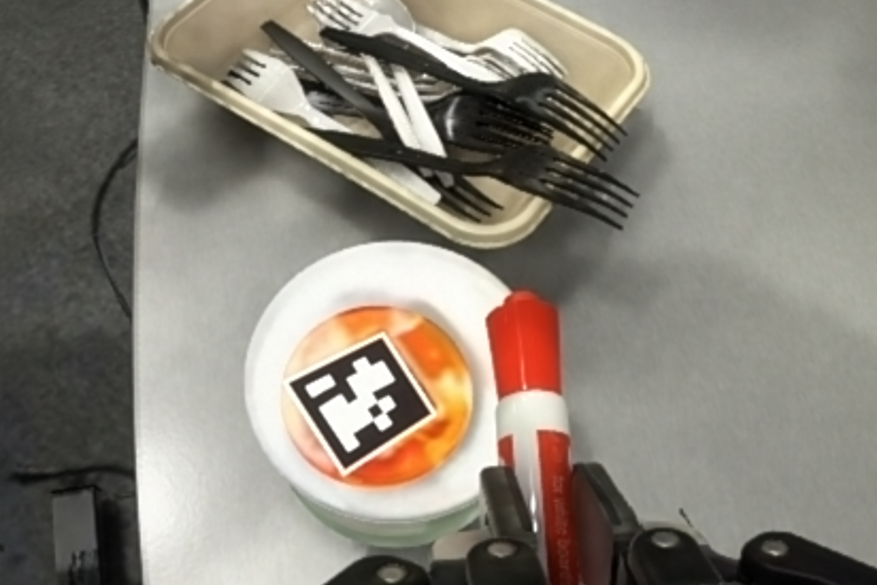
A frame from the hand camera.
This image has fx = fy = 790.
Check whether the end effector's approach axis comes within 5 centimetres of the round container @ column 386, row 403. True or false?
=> true
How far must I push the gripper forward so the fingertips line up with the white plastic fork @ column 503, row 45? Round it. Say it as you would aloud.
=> twenty-four centimetres
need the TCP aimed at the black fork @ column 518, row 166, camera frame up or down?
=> up
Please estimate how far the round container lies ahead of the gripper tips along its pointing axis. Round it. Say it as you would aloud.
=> eight centimetres
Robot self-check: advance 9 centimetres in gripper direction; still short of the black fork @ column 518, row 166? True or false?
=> true
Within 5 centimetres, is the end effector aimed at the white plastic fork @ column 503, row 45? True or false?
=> false
